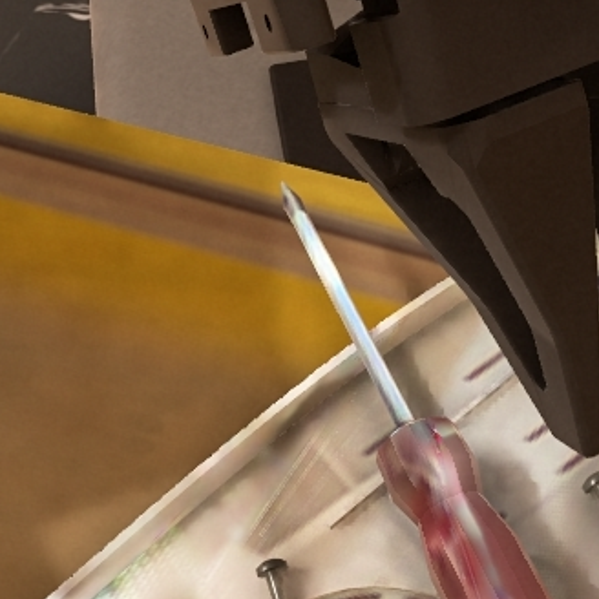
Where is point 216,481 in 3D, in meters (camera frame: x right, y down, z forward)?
(-0.020, 0.043, 0.246)

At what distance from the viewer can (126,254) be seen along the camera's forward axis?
1.042 feet

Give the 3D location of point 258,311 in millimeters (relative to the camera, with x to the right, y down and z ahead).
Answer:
(-12, 4, 302)

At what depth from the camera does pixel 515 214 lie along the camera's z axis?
15.7 centimetres

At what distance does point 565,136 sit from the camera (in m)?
0.15

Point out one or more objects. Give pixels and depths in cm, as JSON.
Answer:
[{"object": "screwdriver", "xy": [417, 453], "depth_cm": 22.7}]

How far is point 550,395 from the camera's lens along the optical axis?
0.20 m

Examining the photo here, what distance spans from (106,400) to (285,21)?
0.17 m

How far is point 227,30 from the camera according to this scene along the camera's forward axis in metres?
0.18

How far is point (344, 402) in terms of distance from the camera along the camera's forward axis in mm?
258

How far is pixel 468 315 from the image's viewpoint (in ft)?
0.89

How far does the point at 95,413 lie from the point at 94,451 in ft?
0.04

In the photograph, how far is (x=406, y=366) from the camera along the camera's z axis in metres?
0.26

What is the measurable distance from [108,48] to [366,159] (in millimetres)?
696
